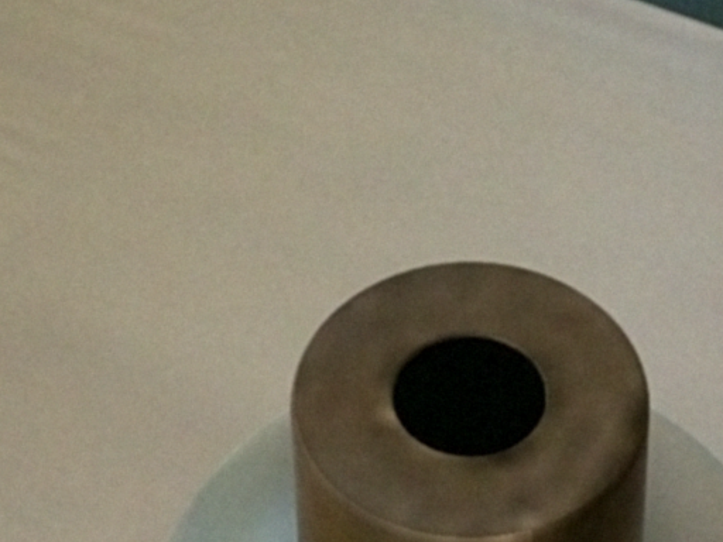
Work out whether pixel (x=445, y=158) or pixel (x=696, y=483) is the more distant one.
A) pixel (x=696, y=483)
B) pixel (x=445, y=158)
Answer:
B
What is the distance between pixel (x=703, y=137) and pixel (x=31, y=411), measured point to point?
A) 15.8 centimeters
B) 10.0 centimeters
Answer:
B
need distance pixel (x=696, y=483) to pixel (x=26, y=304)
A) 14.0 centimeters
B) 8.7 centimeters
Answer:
A
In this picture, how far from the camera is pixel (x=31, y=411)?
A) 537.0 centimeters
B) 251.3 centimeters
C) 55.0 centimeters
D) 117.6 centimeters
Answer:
C
